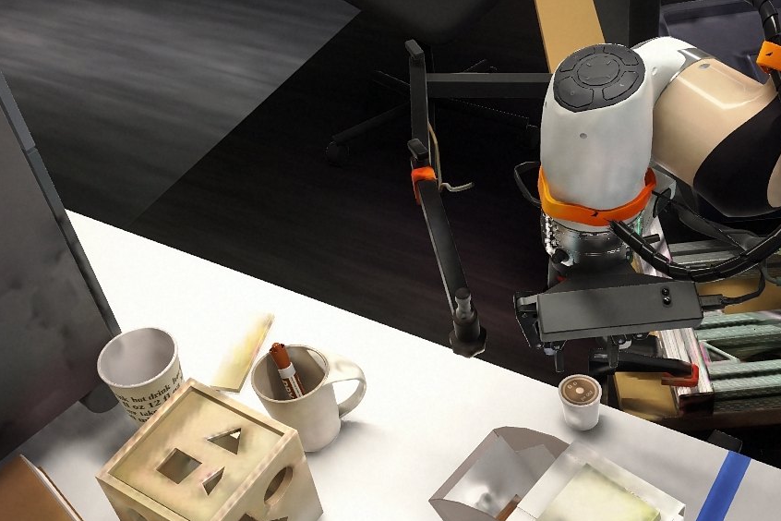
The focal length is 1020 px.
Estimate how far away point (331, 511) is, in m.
1.088
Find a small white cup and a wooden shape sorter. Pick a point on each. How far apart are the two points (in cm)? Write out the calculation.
Small white cup: pixel (575, 409), depth ≈ 109.0 cm
Wooden shape sorter: pixel (211, 424), depth ≈ 101.6 cm
Difference in the image plane ≈ 37.7 cm
Depth difference = 109.0 - 101.6 = 7.4 cm
Distance = √(difference in the image plane² + depth difference²) = √(37.7² + 7.4²) = 38.4 cm
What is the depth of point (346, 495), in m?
1.100
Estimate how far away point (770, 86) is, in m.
0.769
